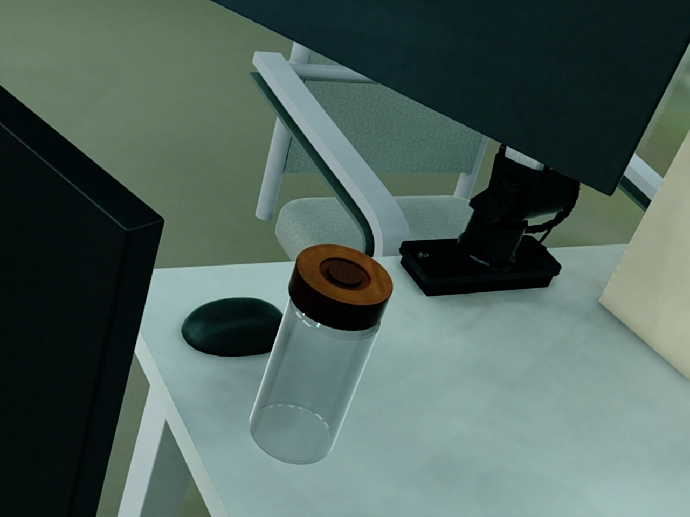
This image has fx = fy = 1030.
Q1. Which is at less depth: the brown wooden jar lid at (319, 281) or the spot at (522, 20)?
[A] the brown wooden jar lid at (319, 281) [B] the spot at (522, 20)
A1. [B]

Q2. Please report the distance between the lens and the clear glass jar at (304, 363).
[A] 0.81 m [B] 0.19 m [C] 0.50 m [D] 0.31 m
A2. [A]

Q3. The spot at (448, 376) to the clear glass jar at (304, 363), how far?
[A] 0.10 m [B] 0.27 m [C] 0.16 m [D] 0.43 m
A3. [B]

